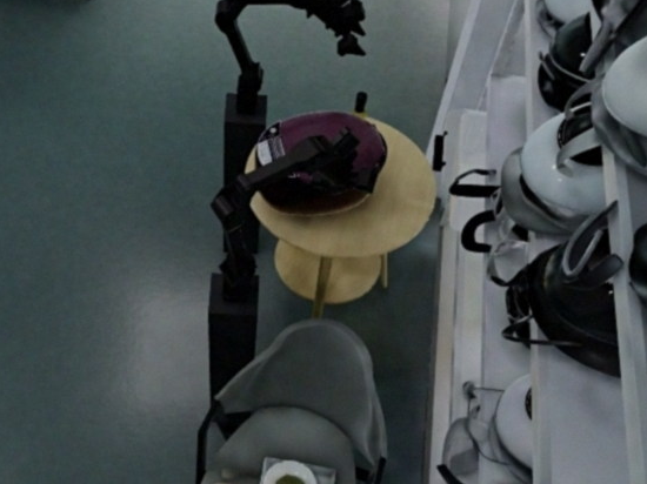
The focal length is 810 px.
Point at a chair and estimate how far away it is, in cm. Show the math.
Pixel: (305, 388)
Edges: (207, 412), (382, 478)
Apparent span = sqrt((382 - 207)^2 + (478 - 412)^2) = 187 px
Actual span: about 50.4 cm
Distance = focal length * actual span / apparent span = 810 * 50.4 / 187 = 218.3 cm
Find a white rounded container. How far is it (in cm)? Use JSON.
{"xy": [509, 446], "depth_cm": 196.8}
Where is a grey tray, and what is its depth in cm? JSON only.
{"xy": [324, 479], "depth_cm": 231.9}
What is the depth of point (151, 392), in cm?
294.9
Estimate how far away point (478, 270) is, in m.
2.866
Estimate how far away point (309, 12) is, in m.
2.391
